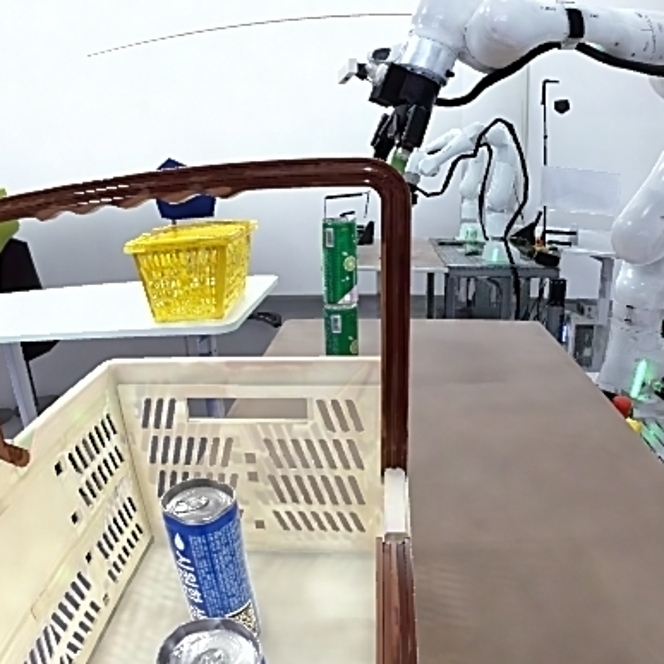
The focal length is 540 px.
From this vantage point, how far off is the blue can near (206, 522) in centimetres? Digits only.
32

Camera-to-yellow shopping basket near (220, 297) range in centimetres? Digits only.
119

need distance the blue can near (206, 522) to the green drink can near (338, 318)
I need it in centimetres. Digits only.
53

